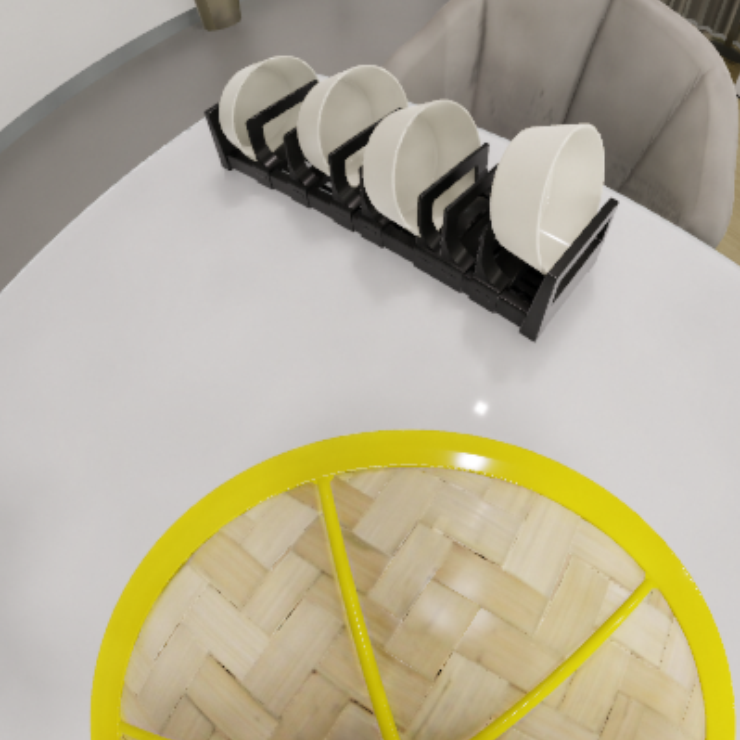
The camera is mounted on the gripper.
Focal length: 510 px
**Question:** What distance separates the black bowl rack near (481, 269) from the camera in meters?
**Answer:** Along the camera's viewing axis, the black bowl rack near (481, 269) is 0.371 m out.

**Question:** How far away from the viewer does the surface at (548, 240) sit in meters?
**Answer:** The surface at (548, 240) appears at a camera distance of 0.374 m.

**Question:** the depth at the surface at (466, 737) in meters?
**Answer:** The surface at (466, 737) appears at a camera distance of 0.100 m.

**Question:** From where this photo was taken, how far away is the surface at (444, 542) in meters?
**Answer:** Along the camera's viewing axis, the surface at (444, 542) is 0.136 m out.

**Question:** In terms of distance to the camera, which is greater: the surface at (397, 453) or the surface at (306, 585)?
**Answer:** Comparing how far the surface at (397, 453) and the surface at (306, 585) are from the camera, the farther is the surface at (397, 453).

